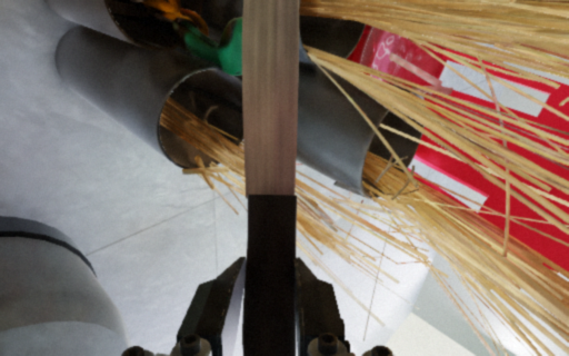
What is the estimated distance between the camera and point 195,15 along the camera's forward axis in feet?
1.128

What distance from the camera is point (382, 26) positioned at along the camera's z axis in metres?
0.293

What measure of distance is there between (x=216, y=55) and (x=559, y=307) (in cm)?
35.2

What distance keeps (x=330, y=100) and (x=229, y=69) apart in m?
0.096

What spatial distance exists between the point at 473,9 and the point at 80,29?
465 millimetres

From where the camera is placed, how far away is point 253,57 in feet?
0.517

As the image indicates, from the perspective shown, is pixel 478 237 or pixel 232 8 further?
pixel 232 8

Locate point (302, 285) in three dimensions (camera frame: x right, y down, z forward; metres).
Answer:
(0.006, 0.037, 0.117)

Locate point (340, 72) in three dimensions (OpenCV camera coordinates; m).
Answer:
(0.049, -0.091, 0.296)

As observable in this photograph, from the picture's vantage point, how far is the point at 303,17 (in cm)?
41.4

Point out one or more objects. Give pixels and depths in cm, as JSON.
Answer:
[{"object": "sticks", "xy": [492, 278], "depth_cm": 27.2}]

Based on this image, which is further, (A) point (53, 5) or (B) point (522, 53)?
(A) point (53, 5)

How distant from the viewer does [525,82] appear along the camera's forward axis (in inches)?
23.87

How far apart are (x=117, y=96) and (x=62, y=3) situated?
141 mm

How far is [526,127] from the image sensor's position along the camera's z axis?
7.24 inches

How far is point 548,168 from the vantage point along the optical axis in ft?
1.869

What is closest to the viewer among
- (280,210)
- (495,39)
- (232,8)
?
(280,210)

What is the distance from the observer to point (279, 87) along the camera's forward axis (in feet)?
0.511
